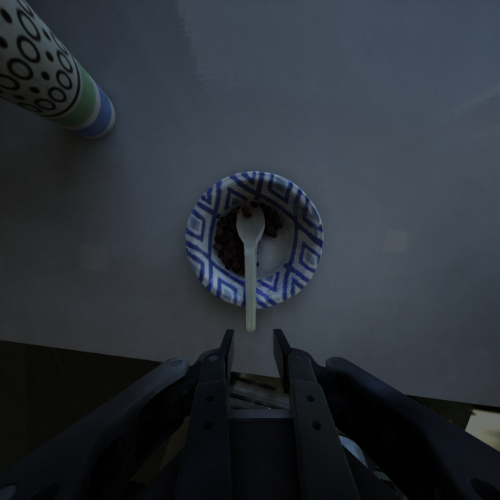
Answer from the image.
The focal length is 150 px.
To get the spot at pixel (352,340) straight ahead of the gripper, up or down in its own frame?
Down

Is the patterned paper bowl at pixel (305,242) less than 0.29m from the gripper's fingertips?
Yes

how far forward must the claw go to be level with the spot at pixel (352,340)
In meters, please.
0.096m

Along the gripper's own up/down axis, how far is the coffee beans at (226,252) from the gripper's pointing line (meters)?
Up by 0.081m

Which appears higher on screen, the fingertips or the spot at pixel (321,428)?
The fingertips

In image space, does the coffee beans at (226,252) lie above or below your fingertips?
Above

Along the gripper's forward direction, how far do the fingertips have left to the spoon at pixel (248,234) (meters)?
0.043m

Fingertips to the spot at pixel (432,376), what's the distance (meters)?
0.316m

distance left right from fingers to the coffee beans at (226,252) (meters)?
Left by 0.034m

